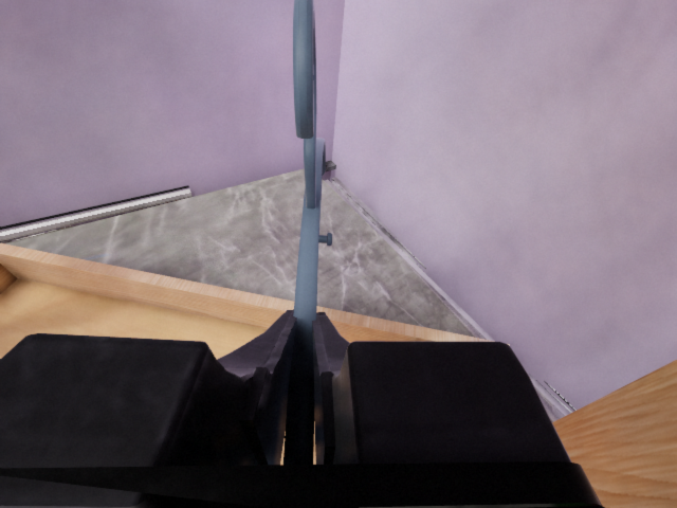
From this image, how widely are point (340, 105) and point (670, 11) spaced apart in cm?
40.4

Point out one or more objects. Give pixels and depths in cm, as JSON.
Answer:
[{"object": "blue-grey hanger", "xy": [304, 16], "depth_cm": 9.2}]

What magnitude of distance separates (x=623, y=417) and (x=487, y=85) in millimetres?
274

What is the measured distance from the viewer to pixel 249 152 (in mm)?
514

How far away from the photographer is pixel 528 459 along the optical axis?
0.096 feet

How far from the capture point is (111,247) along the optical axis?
16.40 inches

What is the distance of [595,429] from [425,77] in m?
0.34

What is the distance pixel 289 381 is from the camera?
11.8 cm

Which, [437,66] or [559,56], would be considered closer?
[559,56]

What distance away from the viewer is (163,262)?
0.41 meters

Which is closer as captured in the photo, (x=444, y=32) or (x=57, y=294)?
(x=444, y=32)

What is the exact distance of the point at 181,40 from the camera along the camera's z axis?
37.0cm

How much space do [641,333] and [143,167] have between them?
23.50 inches

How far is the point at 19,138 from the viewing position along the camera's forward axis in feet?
1.18

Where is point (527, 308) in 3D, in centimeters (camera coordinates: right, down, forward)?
(20.4, 5.9, 33.5)

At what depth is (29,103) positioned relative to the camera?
1.126 ft

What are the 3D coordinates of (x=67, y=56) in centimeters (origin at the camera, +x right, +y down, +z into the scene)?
(-29.0, -21.1, 33.2)
